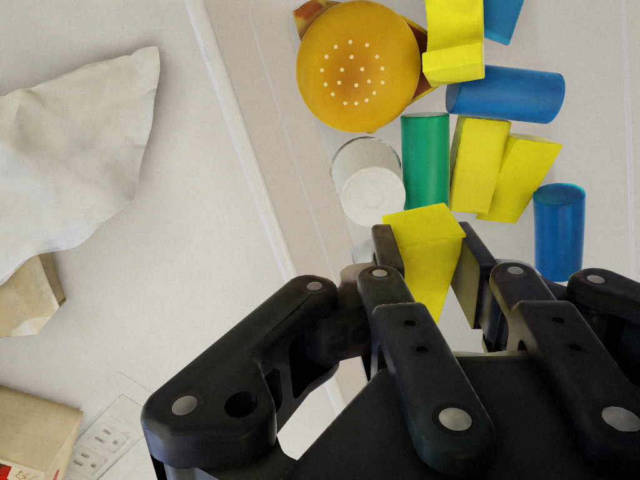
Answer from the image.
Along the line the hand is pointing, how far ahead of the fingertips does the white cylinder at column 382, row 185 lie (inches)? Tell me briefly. Around 3.9 inches forward.
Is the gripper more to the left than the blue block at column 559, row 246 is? Yes
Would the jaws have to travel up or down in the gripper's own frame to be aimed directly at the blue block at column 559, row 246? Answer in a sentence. For pointing at the blue block at column 559, row 246, the required vertical shift in the gripper's frame is down.
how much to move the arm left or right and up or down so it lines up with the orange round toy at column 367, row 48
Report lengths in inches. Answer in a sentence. Move the gripper 0.5 inches left and 2.5 inches up.
